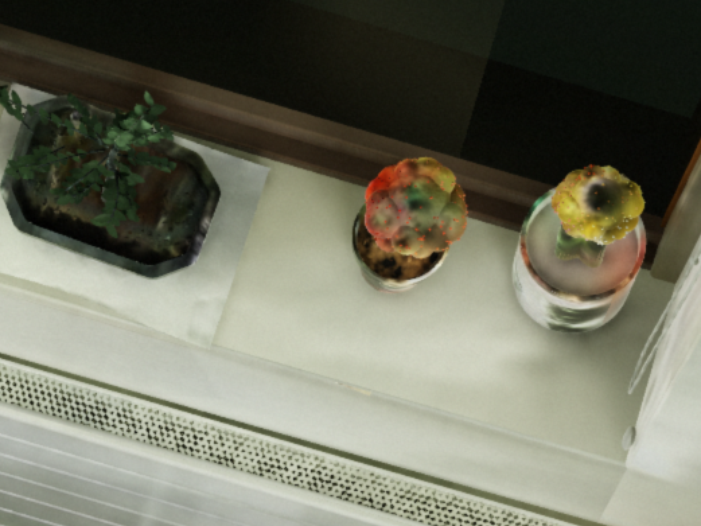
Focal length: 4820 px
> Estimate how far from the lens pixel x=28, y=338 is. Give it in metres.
3.32 metres
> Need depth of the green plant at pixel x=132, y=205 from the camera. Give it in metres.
3.10 metres
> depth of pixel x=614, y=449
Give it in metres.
3.21 metres
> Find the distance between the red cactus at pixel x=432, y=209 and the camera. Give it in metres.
3.10 metres
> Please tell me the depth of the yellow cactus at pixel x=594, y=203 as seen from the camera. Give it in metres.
3.05 metres
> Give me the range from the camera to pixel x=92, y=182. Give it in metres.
3.09 metres
